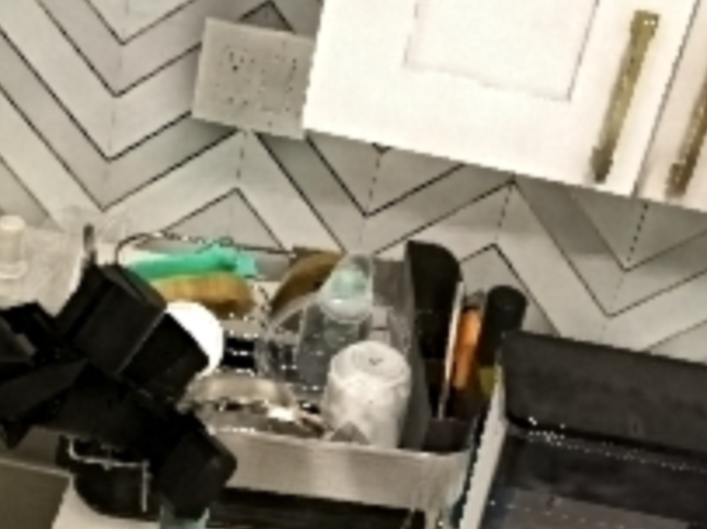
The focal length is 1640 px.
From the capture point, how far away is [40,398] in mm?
1130

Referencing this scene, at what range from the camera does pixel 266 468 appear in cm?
147.1

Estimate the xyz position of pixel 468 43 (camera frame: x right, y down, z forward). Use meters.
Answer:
(0.096, -0.186, 1.382)

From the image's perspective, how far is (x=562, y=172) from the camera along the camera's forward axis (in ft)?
4.702

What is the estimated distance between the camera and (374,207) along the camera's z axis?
1.843 m

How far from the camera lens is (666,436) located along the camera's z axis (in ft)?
4.427

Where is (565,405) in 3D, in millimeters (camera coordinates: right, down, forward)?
(175, 116, 1357)

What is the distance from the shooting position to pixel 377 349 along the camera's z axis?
1562mm

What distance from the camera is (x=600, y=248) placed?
6.050 feet

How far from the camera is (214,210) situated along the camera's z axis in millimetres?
1865

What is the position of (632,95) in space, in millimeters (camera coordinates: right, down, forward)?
(229, -139, 1364)

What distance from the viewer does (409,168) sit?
1.814 m
